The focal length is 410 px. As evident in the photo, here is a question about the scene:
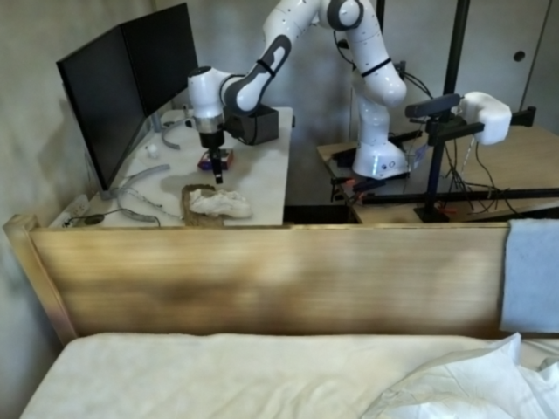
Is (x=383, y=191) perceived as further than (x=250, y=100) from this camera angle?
Yes

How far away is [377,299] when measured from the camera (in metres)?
1.113

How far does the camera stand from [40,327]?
1.263 metres

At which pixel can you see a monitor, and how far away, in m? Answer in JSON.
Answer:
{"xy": [155, 39], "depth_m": 1.746}

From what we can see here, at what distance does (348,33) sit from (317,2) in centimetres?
17.0

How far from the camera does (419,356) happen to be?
1069 mm

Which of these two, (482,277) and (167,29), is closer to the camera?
(482,277)

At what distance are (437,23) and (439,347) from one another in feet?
5.993

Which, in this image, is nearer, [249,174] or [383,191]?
[383,191]

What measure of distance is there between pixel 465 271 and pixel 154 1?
82.61 inches

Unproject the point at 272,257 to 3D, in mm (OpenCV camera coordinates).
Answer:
(-17, 125, 1052)

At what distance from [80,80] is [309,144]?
170.8 cm

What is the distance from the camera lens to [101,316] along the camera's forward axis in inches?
47.63

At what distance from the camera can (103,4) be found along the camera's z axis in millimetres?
1678

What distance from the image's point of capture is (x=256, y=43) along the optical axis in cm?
231.3

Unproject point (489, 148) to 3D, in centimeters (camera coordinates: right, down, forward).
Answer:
(93.6, -27.0, 181.7)

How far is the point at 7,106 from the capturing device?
113.4 centimetres

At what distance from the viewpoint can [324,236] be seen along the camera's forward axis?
100.6 cm
